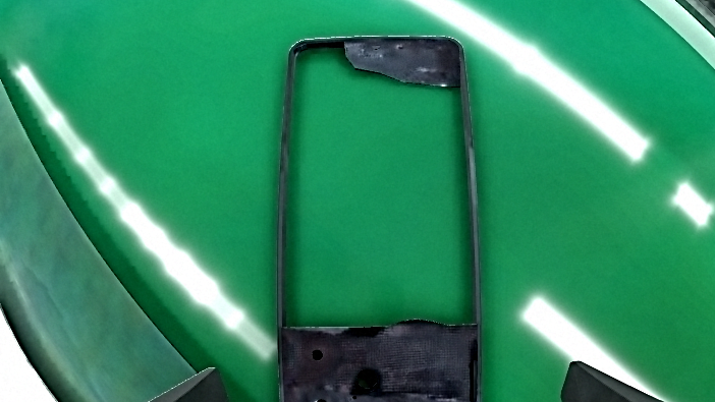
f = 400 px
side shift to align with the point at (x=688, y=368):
5.7 in right
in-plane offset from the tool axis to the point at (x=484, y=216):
1.5 in right, then 1.0 in up
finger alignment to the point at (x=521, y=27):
2.6 in right, then 4.2 in up
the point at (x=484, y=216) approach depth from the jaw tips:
2.8 in
